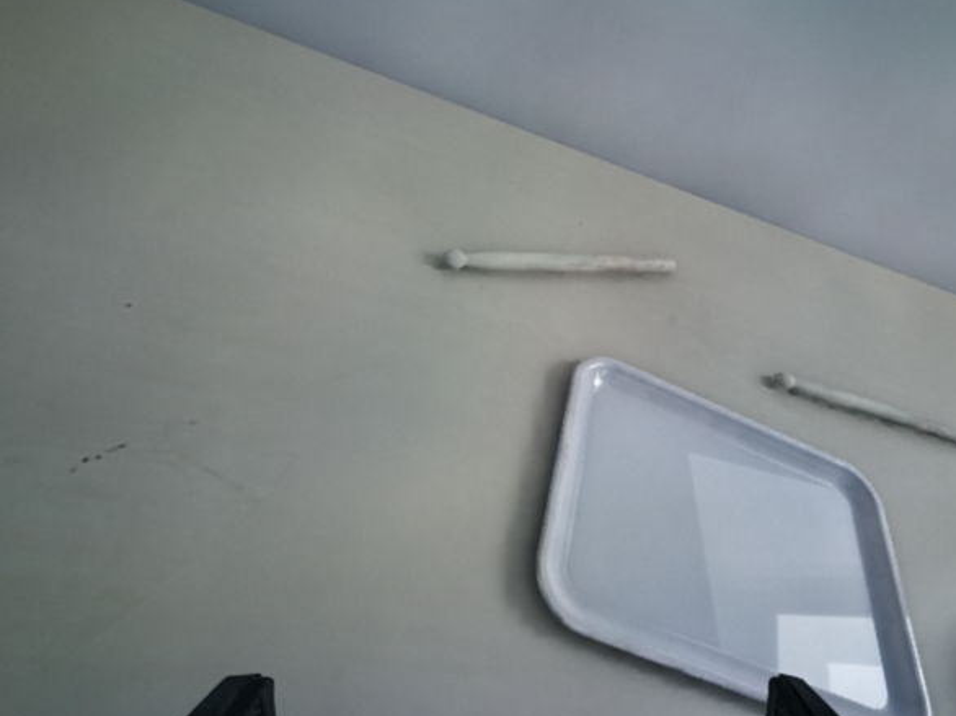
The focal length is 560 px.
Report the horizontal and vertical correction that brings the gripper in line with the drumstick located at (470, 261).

31 millimeters to the left, 44 millimeters up.

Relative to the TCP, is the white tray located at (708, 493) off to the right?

Yep.

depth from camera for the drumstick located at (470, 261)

425 millimeters.

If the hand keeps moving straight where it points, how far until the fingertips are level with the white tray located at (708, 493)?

256 millimeters.

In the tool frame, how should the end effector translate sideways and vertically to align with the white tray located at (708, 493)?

136 millimeters to the right, 104 millimeters down.

